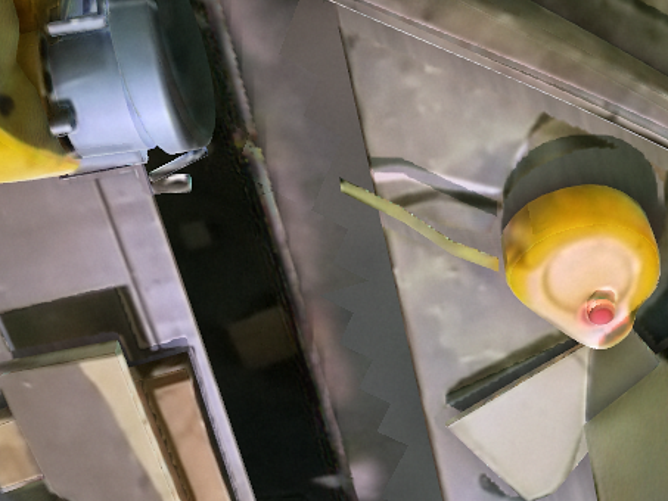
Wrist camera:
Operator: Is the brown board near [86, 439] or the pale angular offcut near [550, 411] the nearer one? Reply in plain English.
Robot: The pale angular offcut, I think.
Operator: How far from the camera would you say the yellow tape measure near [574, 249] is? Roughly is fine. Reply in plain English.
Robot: 0.42 metres.
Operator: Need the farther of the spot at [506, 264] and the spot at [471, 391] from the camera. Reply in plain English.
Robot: The spot at [471, 391], by depth.
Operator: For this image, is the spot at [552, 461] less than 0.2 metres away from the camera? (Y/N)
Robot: N
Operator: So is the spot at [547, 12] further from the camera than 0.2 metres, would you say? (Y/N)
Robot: Y
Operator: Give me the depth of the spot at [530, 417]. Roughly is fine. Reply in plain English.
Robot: The depth is 0.49 metres.
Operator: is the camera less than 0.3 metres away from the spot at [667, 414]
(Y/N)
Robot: N
